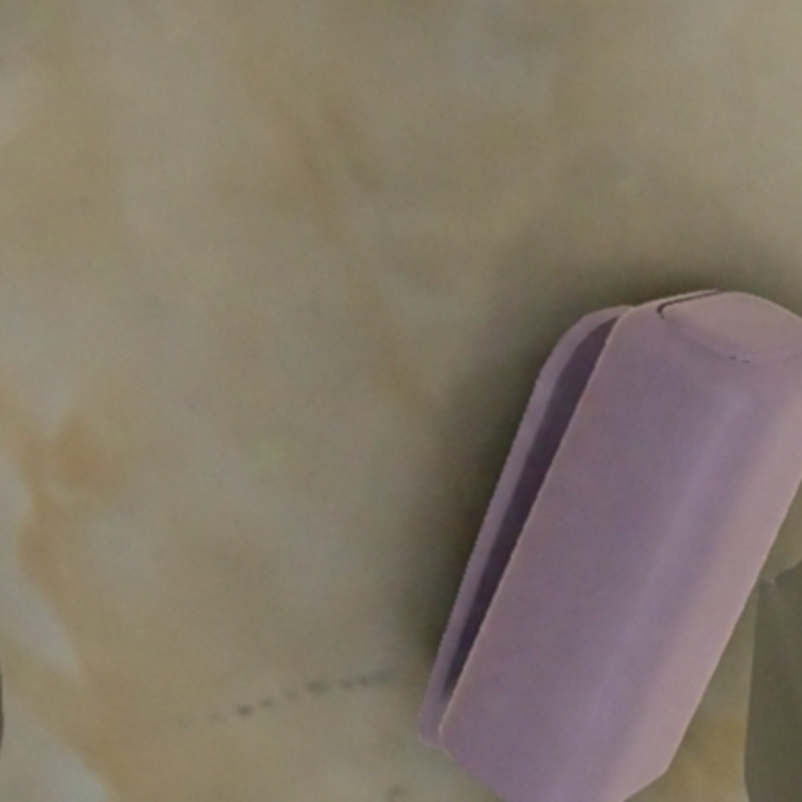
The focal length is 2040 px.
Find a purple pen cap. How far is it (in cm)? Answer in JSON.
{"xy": [726, 382], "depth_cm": 14.8}
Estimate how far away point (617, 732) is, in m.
0.156
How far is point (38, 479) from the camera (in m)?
0.186
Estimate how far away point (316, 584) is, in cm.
18.3
